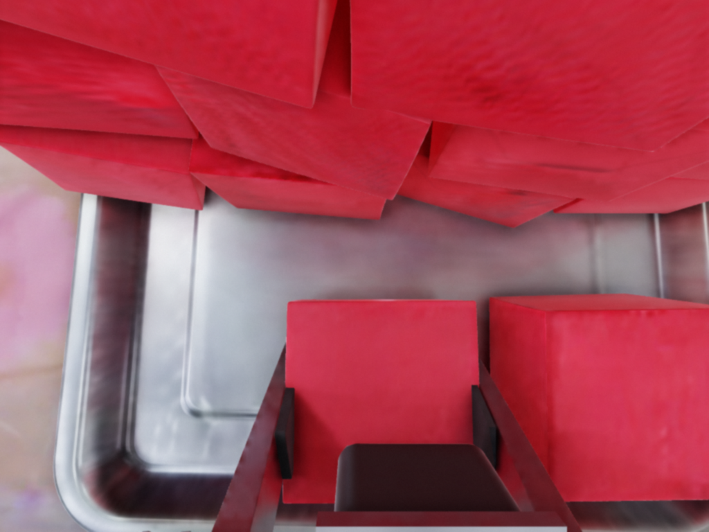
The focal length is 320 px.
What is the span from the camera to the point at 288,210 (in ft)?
0.530

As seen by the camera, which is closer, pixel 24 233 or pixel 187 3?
pixel 187 3

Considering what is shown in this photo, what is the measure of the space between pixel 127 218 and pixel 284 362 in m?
0.116

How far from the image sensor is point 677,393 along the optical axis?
0.111 meters

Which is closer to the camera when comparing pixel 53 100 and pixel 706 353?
pixel 53 100

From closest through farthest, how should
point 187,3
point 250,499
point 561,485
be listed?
1. point 187,3
2. point 250,499
3. point 561,485

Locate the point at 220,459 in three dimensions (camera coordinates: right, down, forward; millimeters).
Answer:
(-65, 94, 156)

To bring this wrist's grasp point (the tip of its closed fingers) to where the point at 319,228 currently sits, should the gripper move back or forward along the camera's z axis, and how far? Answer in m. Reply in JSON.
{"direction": "forward", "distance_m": 0.032}

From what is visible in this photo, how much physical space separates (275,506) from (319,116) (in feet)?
0.355

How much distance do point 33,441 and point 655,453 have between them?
268 millimetres

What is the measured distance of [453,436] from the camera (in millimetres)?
106

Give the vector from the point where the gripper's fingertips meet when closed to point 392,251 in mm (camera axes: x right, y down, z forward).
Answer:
(10, -48, 30)

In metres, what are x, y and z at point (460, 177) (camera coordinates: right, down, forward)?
(0.037, -0.031, 0.114)

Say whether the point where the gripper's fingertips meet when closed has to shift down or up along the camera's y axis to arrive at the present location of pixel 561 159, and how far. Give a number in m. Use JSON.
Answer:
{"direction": "up", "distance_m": 0.070}

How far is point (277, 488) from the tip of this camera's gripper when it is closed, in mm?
56

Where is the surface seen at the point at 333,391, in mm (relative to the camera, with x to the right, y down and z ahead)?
(-7, 42, 107)

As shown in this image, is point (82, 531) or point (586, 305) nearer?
point (586, 305)

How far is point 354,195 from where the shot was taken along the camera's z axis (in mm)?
128

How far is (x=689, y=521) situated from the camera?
0.137 meters

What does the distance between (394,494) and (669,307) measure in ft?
0.438

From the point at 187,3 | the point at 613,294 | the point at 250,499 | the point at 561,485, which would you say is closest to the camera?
the point at 187,3

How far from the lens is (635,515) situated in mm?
140

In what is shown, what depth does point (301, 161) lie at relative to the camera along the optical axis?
103 mm

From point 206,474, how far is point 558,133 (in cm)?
19.3

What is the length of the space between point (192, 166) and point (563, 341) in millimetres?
148

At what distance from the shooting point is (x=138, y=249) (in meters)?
0.165

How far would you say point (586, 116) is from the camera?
2.43 inches
